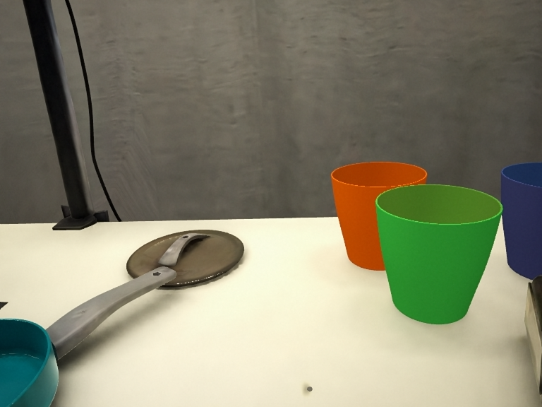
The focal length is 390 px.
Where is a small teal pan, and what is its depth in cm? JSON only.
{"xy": [27, 376], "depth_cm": 24.6}
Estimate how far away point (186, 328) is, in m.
0.284
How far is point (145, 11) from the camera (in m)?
0.827
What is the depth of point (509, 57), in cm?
76.0
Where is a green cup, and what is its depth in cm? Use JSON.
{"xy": [447, 270], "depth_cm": 24.1}
